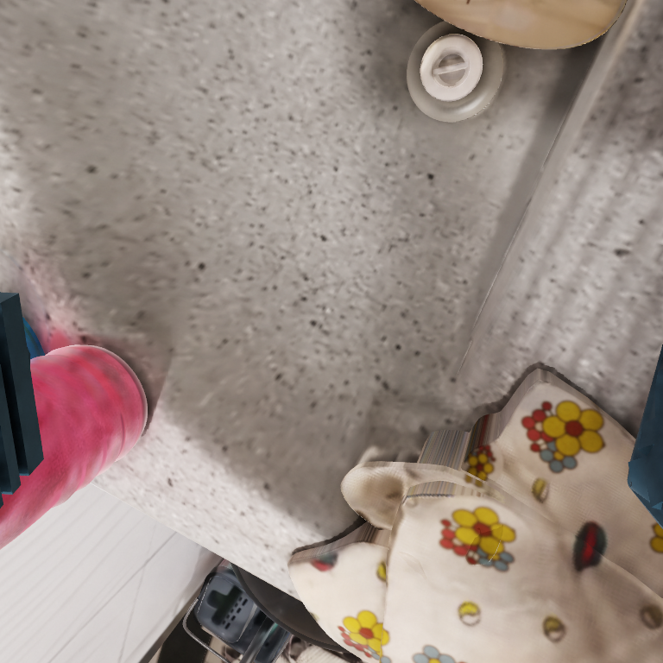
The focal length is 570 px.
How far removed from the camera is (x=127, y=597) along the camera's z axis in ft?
2.869

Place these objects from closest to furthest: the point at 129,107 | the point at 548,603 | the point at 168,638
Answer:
the point at 548,603 → the point at 129,107 → the point at 168,638

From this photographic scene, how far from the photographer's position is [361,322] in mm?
356

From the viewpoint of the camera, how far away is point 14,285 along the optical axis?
27.7cm

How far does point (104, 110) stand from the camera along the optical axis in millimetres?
298

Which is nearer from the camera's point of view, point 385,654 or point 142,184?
point 385,654

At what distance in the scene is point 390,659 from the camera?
24.6cm

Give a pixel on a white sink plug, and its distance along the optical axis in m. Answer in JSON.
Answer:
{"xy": [457, 60], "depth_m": 0.332}

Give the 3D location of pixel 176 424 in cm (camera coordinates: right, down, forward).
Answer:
(-7.5, 4.5, 27.5)

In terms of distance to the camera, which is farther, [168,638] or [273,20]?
[168,638]

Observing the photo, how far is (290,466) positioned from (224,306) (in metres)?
0.105

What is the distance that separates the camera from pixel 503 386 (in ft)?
1.038

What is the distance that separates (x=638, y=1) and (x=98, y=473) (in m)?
0.329

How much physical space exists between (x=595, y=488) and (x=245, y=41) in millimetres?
310

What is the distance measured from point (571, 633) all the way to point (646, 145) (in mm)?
214

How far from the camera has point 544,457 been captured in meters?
0.272

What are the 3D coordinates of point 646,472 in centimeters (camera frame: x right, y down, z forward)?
(4.0, 1.8, 7.3)

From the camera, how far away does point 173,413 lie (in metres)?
0.277
